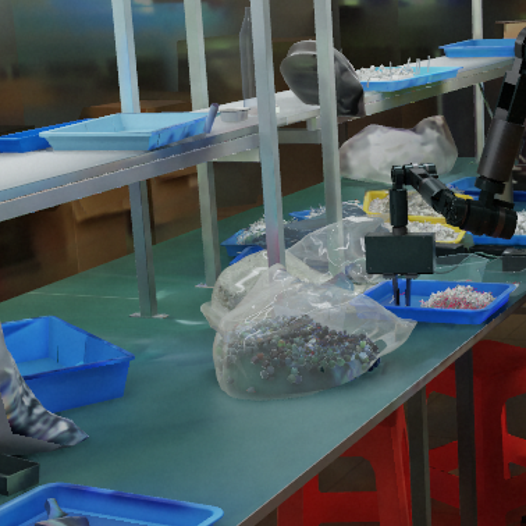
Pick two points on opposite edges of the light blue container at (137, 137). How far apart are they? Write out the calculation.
True size ≈ 32.4 cm
Edges: (47, 140), (214, 123)
Size in the image = √((214 - 47)² + (140 - 123)²) = 168 px
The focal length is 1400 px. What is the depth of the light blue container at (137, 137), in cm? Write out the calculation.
Distance = focal length · true size / size in the image = 1400 · 32.4 / 168 = 270.0 cm
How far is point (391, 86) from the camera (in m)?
3.570
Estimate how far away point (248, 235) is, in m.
3.886
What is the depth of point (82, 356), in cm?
270.7
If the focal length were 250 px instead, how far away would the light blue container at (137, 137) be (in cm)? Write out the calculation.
Distance = focal length · true size / size in the image = 250 · 32.4 / 168 = 48.2 cm
